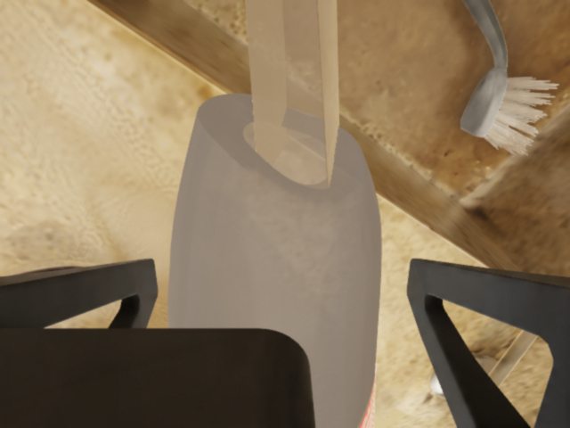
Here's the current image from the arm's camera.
Input: distance camera the point at [238, 41]
Use cm. Write numbers in words.
Output: twenty-five centimetres
Input: Give me the depth of the grey dish brush @ [498, 82]. Use cm. Write numbers in words.
Output: twenty-four centimetres
Input: In this image, which is closer: the point at [454, 275] or the point at [497, 257]?
Output: the point at [454, 275]
Input: Find the depth of the point at [473, 14]. Use cm. Write numbers in words.
Output: twenty-three centimetres
Input: Relative to the camera, is the point at [140, 303] nearer than the point at [69, 392]? Answer yes or no.
Output: no
Input: In this picture, how far from the camera is the point at [483, 387], in cm? Write numbers in words.
Output: nine centimetres
